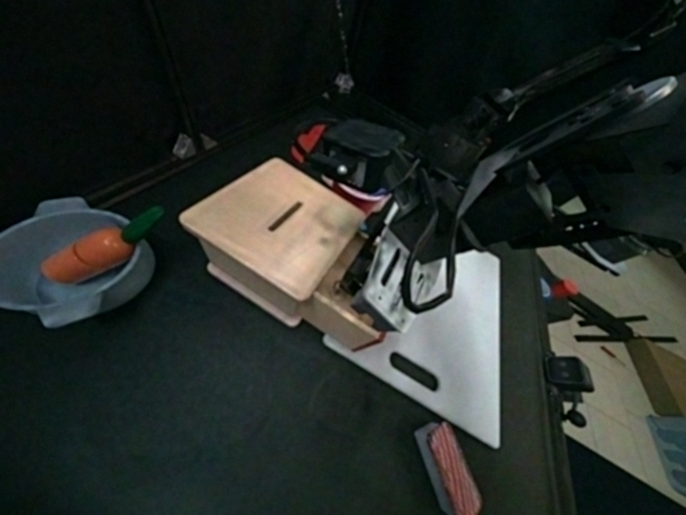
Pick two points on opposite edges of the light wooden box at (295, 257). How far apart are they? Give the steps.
True span ≈ 18.1 cm
Edges: (262, 308), (337, 195)
Span in pixels = sqrt((337 - 262)^2 + (308 - 195)^2) = 136 px
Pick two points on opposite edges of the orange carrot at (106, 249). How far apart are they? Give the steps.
True span ≈ 4.0 cm
Edges: (98, 230), (114, 266)
Span in pixels = sqrt((114 - 98)^2 + (266 - 230)^2) = 39 px
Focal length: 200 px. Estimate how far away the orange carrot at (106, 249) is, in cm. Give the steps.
Depth = focal length * true span / span in pixels = 200 * 4.0 / 39 = 20.5 cm
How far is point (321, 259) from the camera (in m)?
0.216
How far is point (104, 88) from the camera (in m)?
0.241
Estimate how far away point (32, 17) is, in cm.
18.1
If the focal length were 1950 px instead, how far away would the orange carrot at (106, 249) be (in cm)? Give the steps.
Depth = focal length * true span / span in pixels = 1950 * 4.0 / 39 = 200.0 cm
